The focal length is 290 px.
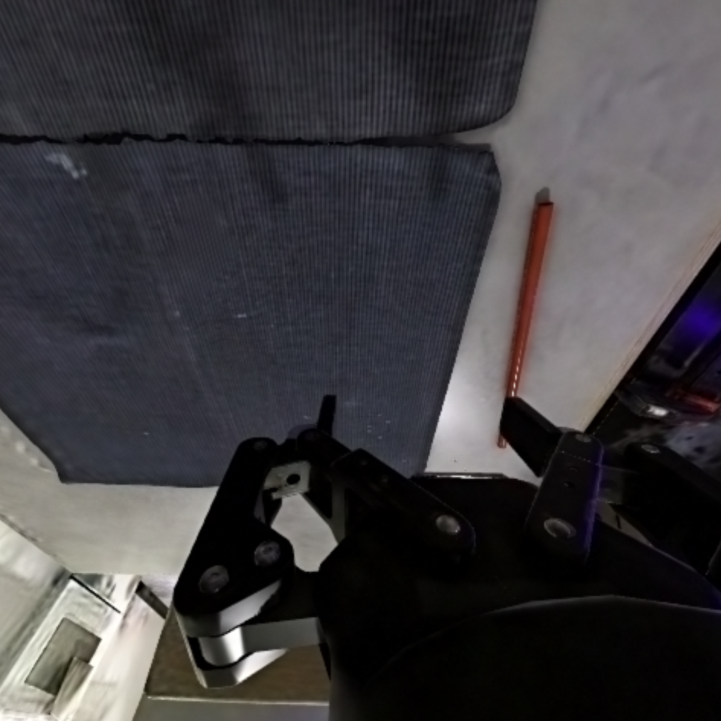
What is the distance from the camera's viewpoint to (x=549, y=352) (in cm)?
25.1

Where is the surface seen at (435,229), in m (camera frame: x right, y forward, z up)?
(0.047, 0.193, 0.082)

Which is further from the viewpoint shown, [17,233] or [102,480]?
[102,480]

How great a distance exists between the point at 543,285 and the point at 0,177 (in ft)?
1.15

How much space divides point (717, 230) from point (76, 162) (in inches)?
15.45

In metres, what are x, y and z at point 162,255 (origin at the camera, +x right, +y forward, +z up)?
(-0.134, 0.193, 0.069)

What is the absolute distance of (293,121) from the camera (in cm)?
16.1

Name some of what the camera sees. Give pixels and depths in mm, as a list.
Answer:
- red straw (529, 299): 215 mm

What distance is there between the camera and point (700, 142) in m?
0.17

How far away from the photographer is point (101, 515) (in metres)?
0.39

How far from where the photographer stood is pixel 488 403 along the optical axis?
0.28 metres

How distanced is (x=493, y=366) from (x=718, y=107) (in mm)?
180

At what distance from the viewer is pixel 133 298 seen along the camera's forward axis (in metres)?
0.21

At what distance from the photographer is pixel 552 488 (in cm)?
7.9

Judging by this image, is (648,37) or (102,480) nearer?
(648,37)

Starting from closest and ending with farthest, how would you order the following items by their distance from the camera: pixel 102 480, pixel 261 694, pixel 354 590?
pixel 354 590
pixel 102 480
pixel 261 694

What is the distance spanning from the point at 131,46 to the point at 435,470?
396 mm

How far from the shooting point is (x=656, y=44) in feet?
0.50
